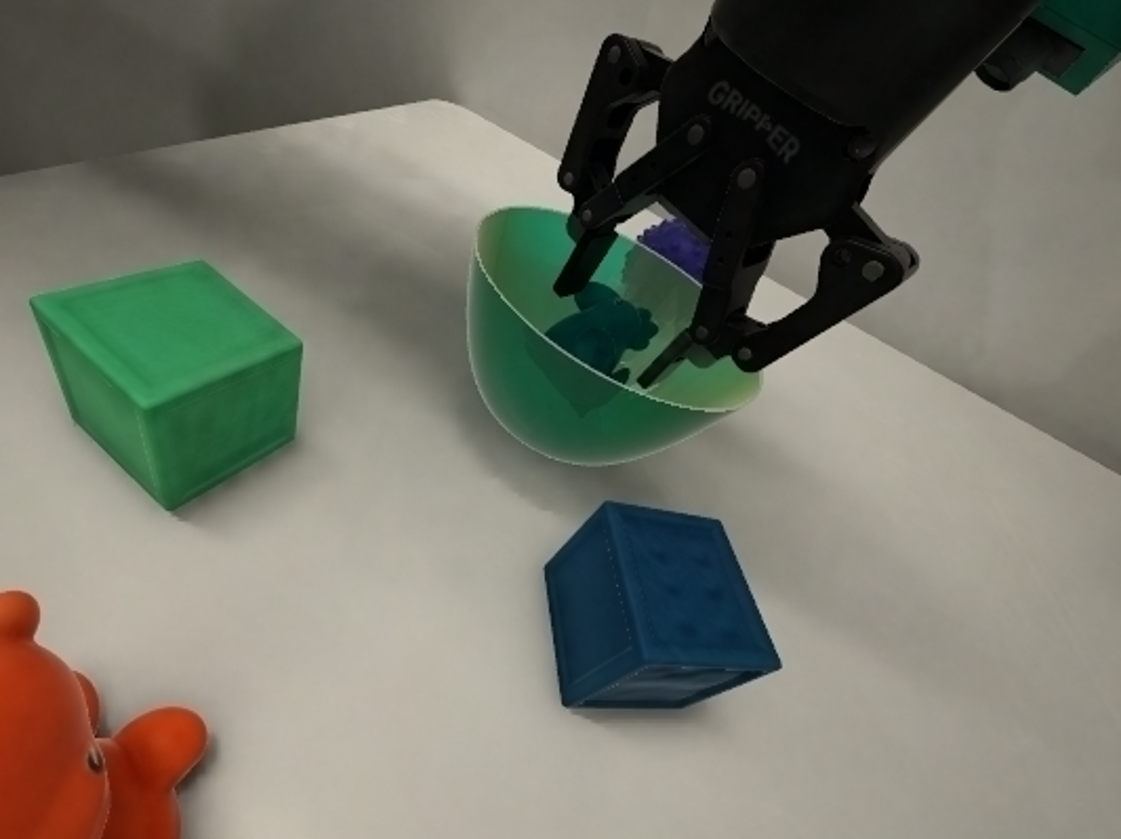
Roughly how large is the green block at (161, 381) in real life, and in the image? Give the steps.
Physical size ≈ 8.4 cm
Edges: (71, 414), (292, 333)
Size in the image = √((292 - 71)² + (414 - 333)²) = 235 px
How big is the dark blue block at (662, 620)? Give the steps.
Physical size ≈ 8.0 cm
Edges: (648, 506), (674, 708)
Size in the image = √((674 - 648)² + (708 - 506)²) = 204 px
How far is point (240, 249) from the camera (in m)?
0.273
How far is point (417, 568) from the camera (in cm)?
18.4
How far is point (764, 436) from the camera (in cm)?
35.5
